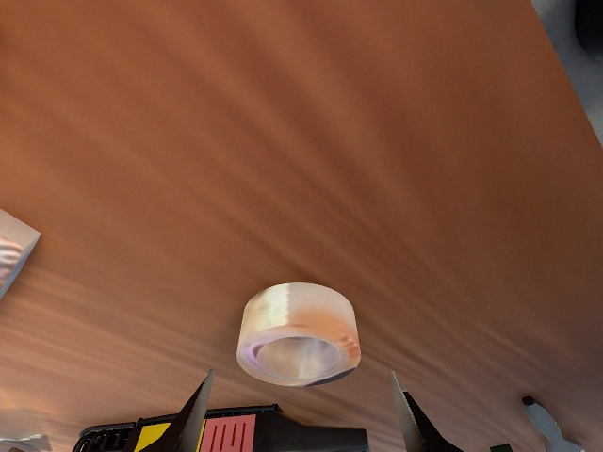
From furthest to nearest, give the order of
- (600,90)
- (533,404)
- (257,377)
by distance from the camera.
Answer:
(600,90), (533,404), (257,377)

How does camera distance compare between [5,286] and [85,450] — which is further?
[85,450]

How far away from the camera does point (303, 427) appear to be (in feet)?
0.620

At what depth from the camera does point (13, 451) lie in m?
0.230

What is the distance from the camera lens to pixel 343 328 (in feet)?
0.362

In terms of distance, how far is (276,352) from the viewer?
0.136 meters

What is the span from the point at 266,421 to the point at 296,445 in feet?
0.074

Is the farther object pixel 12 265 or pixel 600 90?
pixel 600 90

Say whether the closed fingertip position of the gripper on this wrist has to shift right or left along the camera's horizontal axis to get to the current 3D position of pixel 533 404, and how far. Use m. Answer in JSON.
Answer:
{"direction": "right", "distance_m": 0.141}

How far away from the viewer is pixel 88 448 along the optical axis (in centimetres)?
20.0

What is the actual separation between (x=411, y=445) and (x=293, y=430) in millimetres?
115

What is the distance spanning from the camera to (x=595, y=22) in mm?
248

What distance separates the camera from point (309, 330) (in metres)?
0.107

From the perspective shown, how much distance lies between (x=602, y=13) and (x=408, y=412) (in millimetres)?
341

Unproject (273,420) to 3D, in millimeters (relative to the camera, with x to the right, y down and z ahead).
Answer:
(-17, 121, 186)

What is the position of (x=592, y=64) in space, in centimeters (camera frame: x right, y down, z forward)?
(28.1, -15.6, 28.9)

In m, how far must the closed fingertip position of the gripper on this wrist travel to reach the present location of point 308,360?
0.021

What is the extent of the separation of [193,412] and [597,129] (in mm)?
461

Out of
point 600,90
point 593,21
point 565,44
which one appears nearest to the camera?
point 593,21

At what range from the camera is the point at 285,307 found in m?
0.111

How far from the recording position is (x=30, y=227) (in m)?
0.101

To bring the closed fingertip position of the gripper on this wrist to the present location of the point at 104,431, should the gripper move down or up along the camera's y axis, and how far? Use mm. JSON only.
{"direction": "down", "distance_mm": 90}

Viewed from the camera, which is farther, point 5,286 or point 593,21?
point 593,21

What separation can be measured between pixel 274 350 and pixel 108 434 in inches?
6.45

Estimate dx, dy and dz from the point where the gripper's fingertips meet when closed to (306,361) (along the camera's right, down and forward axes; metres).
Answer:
(0.002, 0.005, 0.020)

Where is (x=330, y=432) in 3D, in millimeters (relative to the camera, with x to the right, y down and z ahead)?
(18, 127, 183)
